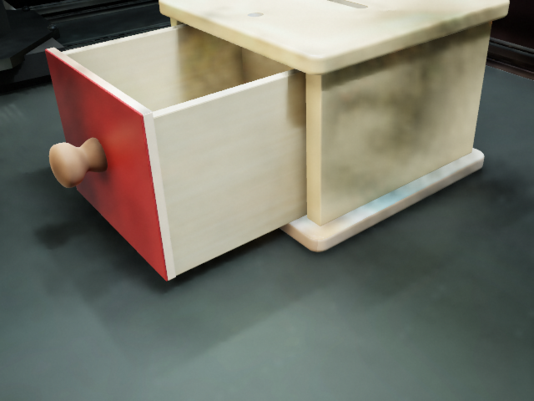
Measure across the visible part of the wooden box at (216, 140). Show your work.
Physical size ≈ 24.6 cm
Edges: (66, 140), (473, 140)
Size in the image = 473 - 66 = 407 px
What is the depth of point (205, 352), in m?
0.270
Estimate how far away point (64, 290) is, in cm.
30.9
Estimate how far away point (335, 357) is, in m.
0.265
